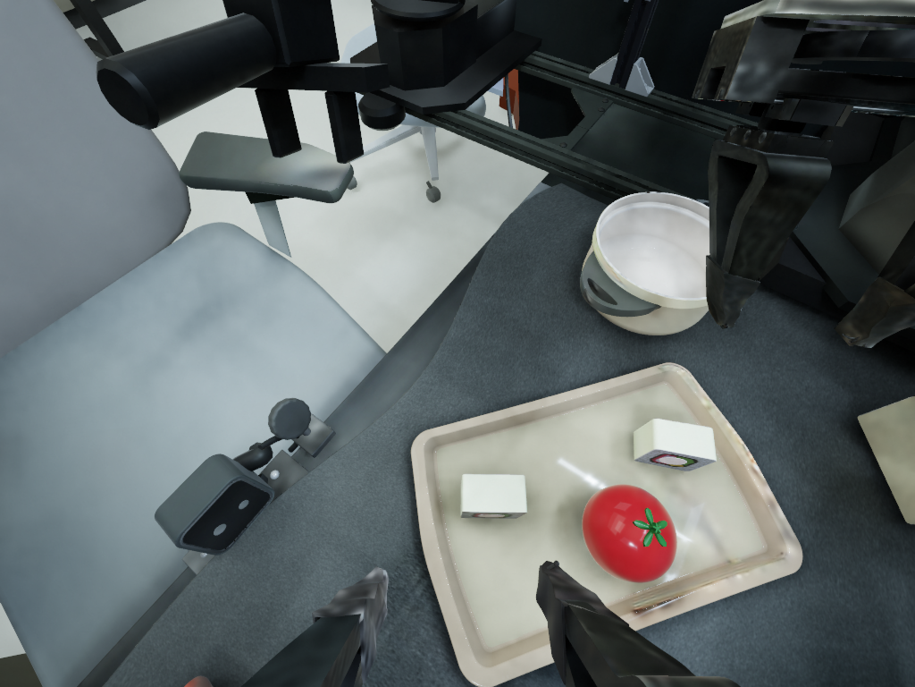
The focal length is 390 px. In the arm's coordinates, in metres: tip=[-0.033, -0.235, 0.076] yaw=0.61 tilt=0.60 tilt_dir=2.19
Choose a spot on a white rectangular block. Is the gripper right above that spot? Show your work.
White rectangular block: at (491, 496)
Going straight down, the gripper lands at: (462, 571)
Offset right in the image ≈ 0.017 m
Offset up in the image ≈ 0.037 m
Image right, in the arm's axes = (cos(yaw), sin(yaw)) = (cos(0.61), sin(0.61)) = (0.820, 0.573)
Image up, in the arm's axes = (-sin(yaw), cos(yaw)) = (-0.573, 0.820)
Move = offset right × image right + offset up × image up = 0.017 × (0.820, 0.573) + 0.037 × (-0.573, 0.820) = (-0.007, 0.040) m
Goal = tip + move = (-0.033, -0.235) + (-0.007, 0.040) = (-0.040, -0.195) m
Distance to move = √((-0.007)² + 0.040²) = 0.041 m
Lined up (within 0.02 m)? 0.041 ≥ 0.02, so no
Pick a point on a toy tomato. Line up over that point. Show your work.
Toy tomato: at (634, 520)
Going straight down, the gripper lands at: (462, 571)
Offset right in the image ≈ 0.093 m
Offset up in the image ≈ 0.024 m
Image right, in the arm's axes = (cos(yaw), sin(yaw)) = (cos(0.61), sin(0.61)) = (0.820, 0.573)
Image up, in the arm's axes = (-sin(yaw), cos(yaw)) = (-0.573, 0.820)
Move = offset right × image right + offset up × image up = 0.093 × (0.820, 0.573) + 0.024 × (-0.573, 0.820) = (0.063, 0.073) m
Goal = tip + move = (-0.033, -0.235) + (0.063, 0.073) = (0.030, -0.162) m
Distance to move = √(0.063² + 0.073²) = 0.096 m
Lined up before moving (within 0.02 m)? 0.096 ≥ 0.02, so no
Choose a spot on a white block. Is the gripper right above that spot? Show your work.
White block: at (648, 447)
Going straight down, the gripper lands at: (462, 571)
Offset right in the image ≈ 0.119 m
Offset up in the image ≈ 0.068 m
Image right, in the arm's axes = (cos(yaw), sin(yaw)) = (cos(0.61), sin(0.61)) = (0.820, 0.573)
Image up, in the arm's axes = (-sin(yaw), cos(yaw)) = (-0.573, 0.820)
Move = offset right × image right + offset up × image up = 0.119 × (0.820, 0.573) + 0.068 × (-0.573, 0.820) = (0.059, 0.124) m
Goal = tip + move = (-0.033, -0.235) + (0.059, 0.124) = (0.026, -0.111) m
Distance to move = √(0.059² + 0.124²) = 0.137 m
Lined up (within 0.02 m)? 0.137 ≥ 0.02, so no
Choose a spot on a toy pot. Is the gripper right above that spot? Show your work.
Toy pot: at (652, 275)
Going straight down, the gripper lands at: (462, 571)
Offset right in the image ≈ 0.173 m
Offset up in the image ≈ 0.230 m
Image right, in the arm's axes = (cos(yaw), sin(yaw)) = (cos(0.61), sin(0.61)) = (0.820, 0.573)
Image up, in the arm's axes = (-sin(yaw), cos(yaw)) = (-0.573, 0.820)
Move = offset right × image right + offset up × image up = 0.173 × (0.820, 0.573) + 0.230 × (-0.573, 0.820) = (0.010, 0.288) m
Goal = tip + move = (-0.033, -0.235) + (0.010, 0.288) = (-0.023, 0.053) m
Distance to move = √(0.010² + 0.288²) = 0.288 m
Lined up (within 0.02 m)? 0.288 ≥ 0.02, so no
